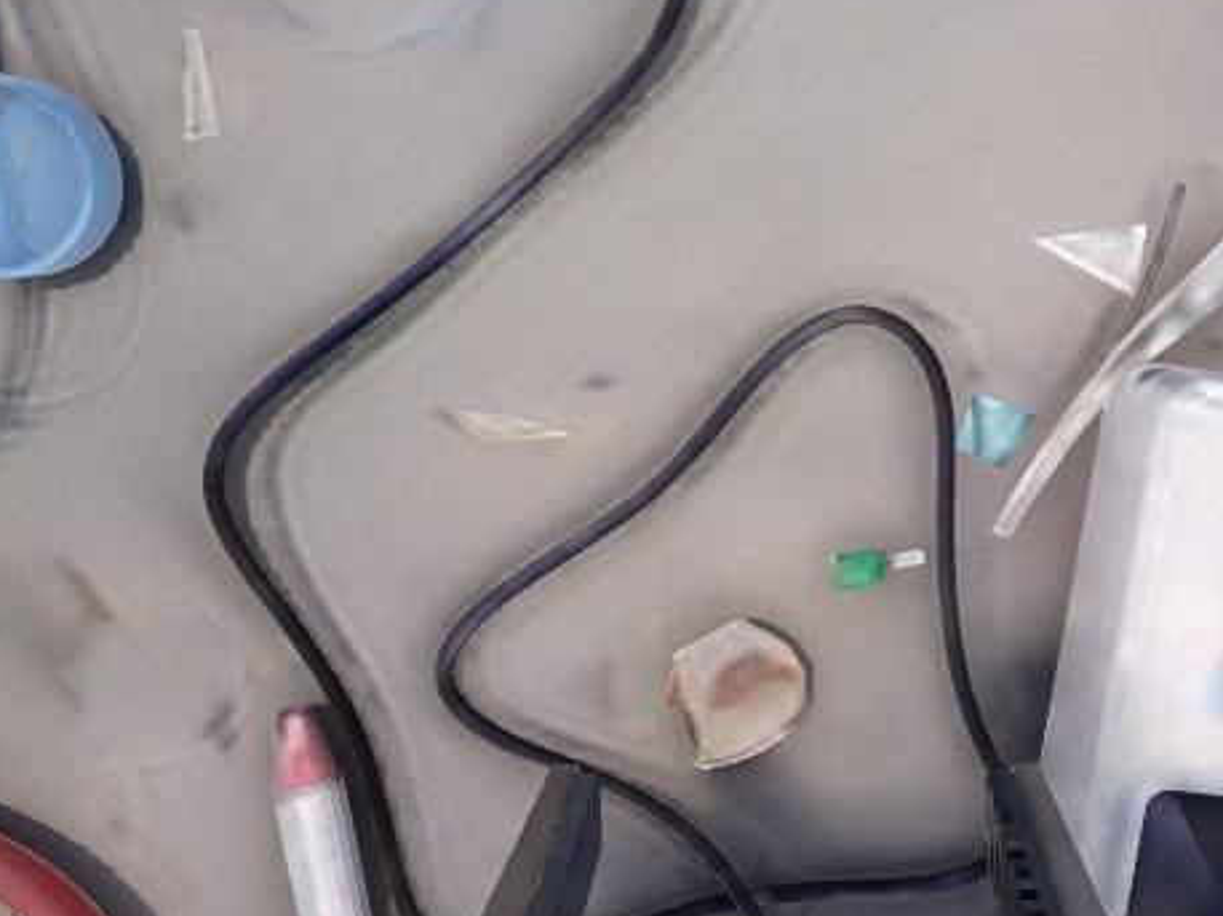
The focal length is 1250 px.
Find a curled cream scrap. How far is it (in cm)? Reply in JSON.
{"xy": [754, 703], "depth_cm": 21.9}
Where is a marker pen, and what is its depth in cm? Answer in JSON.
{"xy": [327, 839], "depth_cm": 21.8}
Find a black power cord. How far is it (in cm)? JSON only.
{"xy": [642, 498], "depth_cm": 22.0}
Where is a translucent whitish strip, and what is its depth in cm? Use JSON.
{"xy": [1122, 353], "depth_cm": 21.9}
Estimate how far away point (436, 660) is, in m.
0.223
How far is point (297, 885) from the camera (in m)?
0.219
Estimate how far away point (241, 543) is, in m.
0.216
